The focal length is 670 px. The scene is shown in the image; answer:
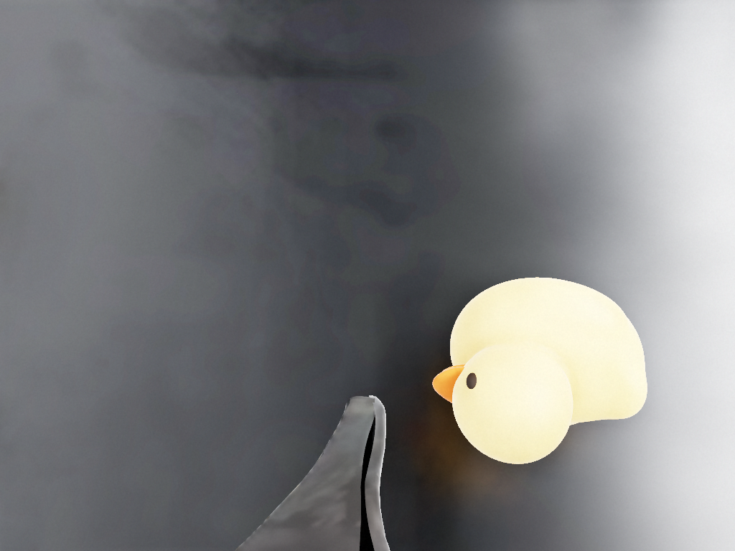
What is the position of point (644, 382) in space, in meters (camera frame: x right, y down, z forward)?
(0.068, 0.026, 0.165)

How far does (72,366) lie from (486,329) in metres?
0.119

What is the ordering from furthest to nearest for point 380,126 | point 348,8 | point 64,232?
point 348,8 → point 380,126 → point 64,232

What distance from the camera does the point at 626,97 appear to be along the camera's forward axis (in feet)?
0.801

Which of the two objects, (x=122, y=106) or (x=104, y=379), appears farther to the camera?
(x=122, y=106)

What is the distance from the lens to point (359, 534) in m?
0.072

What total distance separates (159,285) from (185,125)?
0.061 m

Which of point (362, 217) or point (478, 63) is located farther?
point (478, 63)

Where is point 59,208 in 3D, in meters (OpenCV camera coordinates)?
(-0.100, -0.022, 0.217)

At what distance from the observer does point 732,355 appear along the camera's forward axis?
0.201 meters

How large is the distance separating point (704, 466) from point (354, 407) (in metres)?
0.128

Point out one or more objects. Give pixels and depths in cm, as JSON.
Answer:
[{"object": "yellow toy duck", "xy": [512, 357], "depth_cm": 15.5}]

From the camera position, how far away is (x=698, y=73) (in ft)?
0.821

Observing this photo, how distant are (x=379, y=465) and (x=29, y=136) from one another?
0.638 ft

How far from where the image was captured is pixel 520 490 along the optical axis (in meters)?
0.182

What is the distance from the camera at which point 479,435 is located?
0.502 feet

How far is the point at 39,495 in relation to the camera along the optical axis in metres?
0.178

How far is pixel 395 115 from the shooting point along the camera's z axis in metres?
0.237
